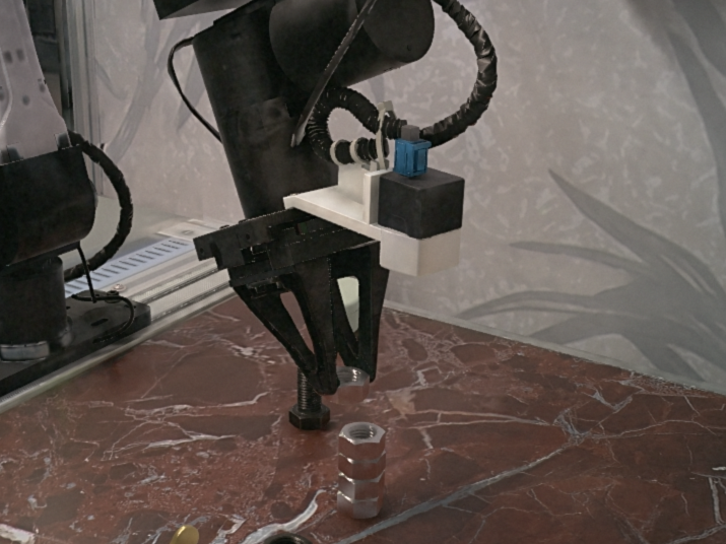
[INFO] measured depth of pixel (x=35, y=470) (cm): 68
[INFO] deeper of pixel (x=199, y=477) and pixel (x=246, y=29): pixel (x=199, y=477)
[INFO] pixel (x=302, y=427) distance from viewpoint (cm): 73
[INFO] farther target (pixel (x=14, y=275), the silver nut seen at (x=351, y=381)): pixel (x=14, y=275)
